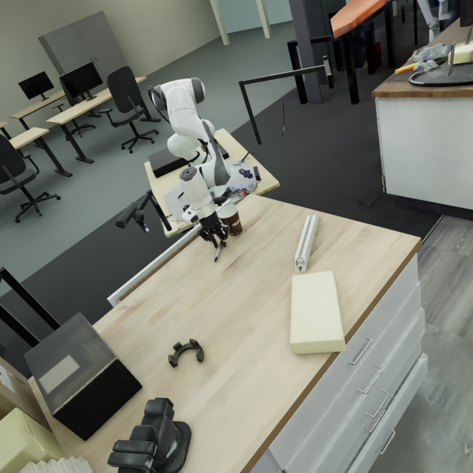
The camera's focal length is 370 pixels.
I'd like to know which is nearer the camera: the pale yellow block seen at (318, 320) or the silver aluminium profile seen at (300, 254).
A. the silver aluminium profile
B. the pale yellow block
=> B
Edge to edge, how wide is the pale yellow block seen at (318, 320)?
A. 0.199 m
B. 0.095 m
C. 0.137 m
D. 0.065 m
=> C
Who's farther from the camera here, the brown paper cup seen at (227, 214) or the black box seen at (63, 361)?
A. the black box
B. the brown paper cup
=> B
